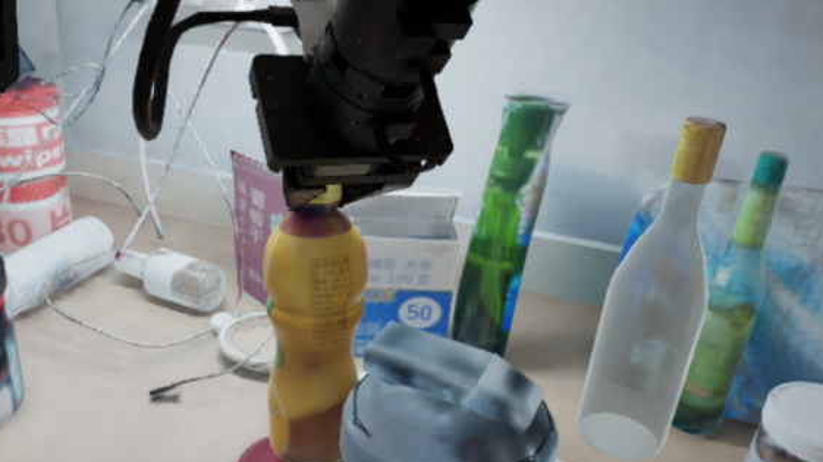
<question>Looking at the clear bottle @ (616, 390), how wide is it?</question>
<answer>7.2 cm.</answer>
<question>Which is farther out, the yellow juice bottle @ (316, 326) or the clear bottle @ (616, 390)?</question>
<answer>The clear bottle.</answer>
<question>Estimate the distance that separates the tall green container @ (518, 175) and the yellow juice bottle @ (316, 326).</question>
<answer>26.6 cm.</answer>
